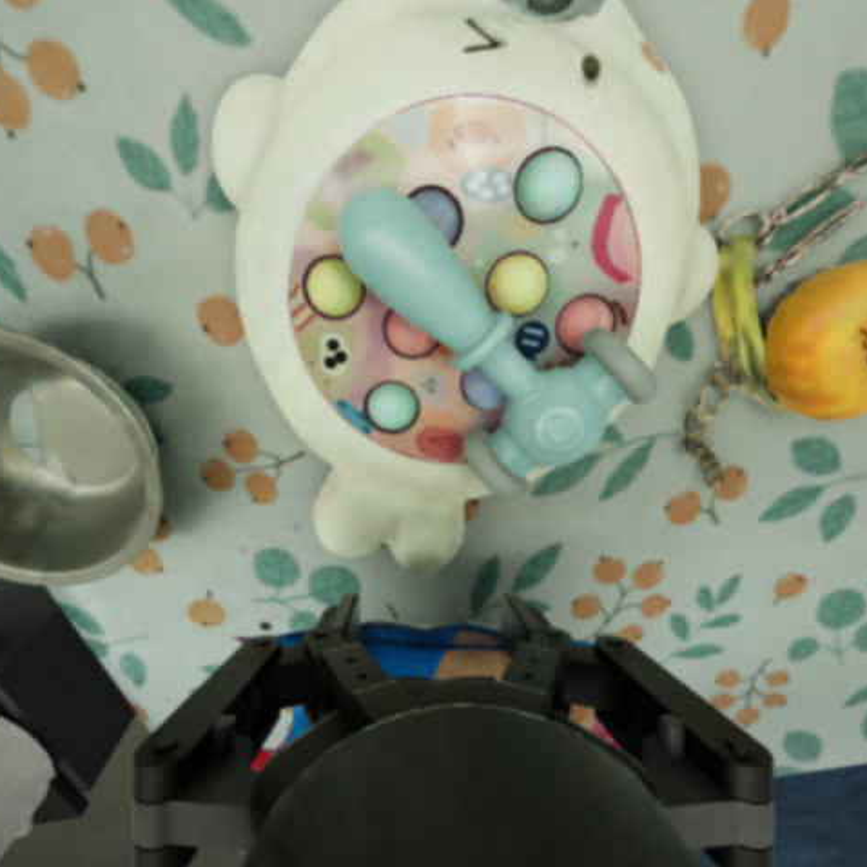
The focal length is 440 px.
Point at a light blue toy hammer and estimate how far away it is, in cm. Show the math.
Position in the image: (456, 318)
Opposite edges: (371, 188), (587, 451)
Size in pixels = sqrt((587 - 371)^2 + (451 - 188)^2) = 340 px
Actual size: about 11.6 cm
Distance = focal length * actual size / size in pixels = 440 * 11.6 / 340 = 15.0 cm
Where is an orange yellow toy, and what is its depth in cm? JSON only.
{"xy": [840, 325], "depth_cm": 19.5}
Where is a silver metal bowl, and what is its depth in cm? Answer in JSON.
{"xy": [84, 528], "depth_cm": 25.1}
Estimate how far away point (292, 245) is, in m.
0.168
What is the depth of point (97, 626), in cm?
30.2
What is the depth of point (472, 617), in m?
0.301
